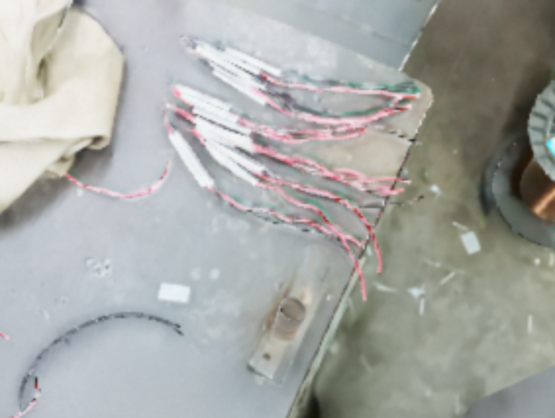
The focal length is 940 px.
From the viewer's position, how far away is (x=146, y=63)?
764 millimetres

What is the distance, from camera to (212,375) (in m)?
0.69

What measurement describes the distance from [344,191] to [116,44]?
22.3cm

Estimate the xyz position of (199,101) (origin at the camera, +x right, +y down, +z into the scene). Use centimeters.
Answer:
(-6.3, -8.5, 74.7)

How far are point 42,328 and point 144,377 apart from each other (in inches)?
3.44

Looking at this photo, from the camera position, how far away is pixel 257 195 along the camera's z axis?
0.73m

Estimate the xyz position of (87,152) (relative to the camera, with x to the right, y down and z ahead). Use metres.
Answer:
(-0.152, -0.046, 0.742)

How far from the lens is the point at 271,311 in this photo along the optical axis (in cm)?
70.6

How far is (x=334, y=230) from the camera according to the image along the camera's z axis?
2.358ft

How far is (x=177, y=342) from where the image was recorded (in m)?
0.70

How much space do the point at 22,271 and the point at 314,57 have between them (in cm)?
28.8

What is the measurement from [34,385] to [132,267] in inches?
4.53

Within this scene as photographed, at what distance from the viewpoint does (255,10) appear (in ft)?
2.67

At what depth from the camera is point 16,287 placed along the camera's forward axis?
70.9 cm
